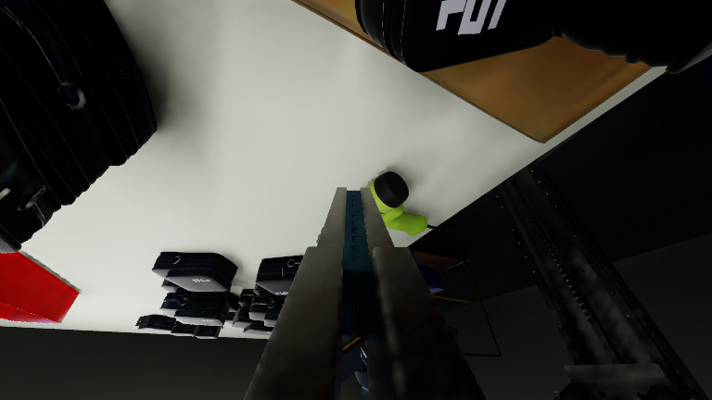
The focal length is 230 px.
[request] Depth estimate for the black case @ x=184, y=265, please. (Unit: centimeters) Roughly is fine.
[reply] around 60 cm
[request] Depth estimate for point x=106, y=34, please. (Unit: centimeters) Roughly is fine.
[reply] around 21 cm
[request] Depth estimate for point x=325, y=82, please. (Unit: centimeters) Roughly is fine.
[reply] around 26 cm
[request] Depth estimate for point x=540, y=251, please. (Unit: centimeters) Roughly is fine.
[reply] around 59 cm
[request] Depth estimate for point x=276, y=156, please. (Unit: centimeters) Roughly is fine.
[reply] around 35 cm
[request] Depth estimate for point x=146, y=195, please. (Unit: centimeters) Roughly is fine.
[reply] around 43 cm
